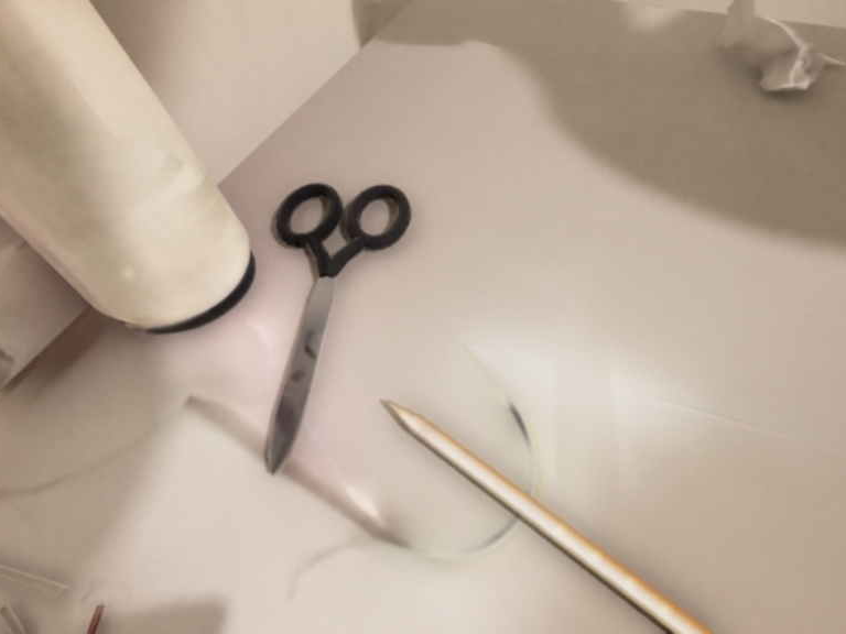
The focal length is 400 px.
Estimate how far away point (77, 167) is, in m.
0.09
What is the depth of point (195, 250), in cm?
11.9
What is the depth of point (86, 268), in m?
0.11
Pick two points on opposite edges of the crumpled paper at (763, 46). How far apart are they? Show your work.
Real span: about 6.6 cm
Endpoints: (728, 20), (812, 82)
Span in the image = sqrt((812 - 728)^2 + (82 - 20)^2) = 104 px
